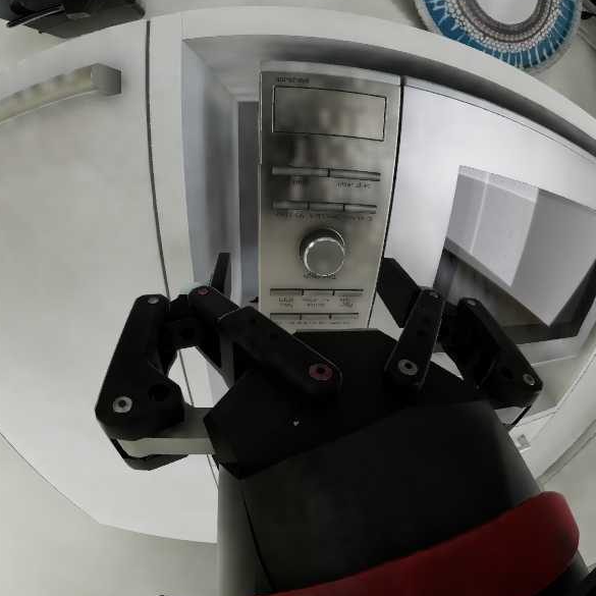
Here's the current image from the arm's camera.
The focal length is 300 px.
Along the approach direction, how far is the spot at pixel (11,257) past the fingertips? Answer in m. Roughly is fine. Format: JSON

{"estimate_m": 0.02}

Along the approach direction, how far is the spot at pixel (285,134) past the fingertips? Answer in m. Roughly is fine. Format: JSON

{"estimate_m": 0.03}

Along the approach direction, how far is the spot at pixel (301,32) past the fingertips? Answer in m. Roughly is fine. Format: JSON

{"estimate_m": 0.02}

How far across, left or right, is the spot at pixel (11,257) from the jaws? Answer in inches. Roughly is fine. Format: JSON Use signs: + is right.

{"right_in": -9}

